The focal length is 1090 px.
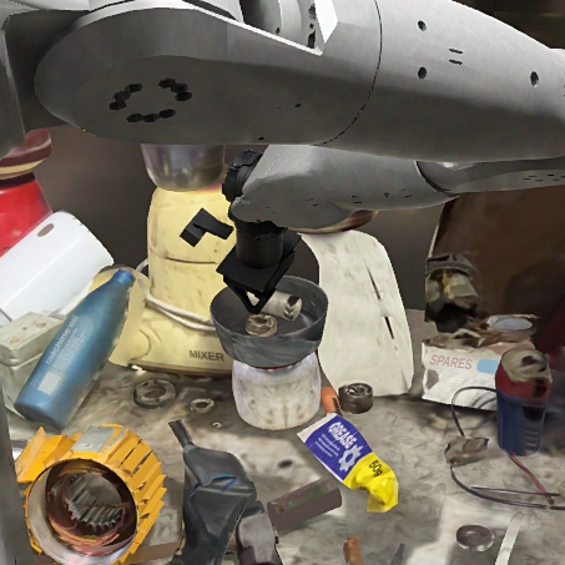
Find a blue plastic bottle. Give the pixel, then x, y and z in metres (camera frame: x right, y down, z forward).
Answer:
(55, 407), at (-0.308, 0.169, 1.487)

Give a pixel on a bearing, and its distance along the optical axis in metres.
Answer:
(358, 397), 1.508 metres

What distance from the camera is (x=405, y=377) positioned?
5.036 feet

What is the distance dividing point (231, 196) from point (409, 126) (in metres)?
0.571

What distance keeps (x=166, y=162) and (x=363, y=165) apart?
1.622 ft

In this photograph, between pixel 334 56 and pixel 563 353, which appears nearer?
pixel 334 56

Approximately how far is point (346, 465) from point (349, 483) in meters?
0.030

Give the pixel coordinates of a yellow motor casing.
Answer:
(96, 543)

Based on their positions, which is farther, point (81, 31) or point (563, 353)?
point (563, 353)

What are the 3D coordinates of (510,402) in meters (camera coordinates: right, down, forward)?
(0.290, 0.152, 1.372)

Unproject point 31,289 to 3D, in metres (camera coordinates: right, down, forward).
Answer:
(-0.367, 0.011, 1.603)

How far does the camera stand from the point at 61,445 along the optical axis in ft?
4.210

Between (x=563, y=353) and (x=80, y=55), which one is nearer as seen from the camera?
(x=80, y=55)

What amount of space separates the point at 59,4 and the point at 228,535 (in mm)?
834

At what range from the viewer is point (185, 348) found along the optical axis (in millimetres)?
1605

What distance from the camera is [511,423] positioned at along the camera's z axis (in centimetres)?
139.1

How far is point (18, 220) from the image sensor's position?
5.507ft

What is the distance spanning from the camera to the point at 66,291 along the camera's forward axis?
163.1cm

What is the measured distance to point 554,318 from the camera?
4.795 feet

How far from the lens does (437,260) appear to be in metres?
1.532
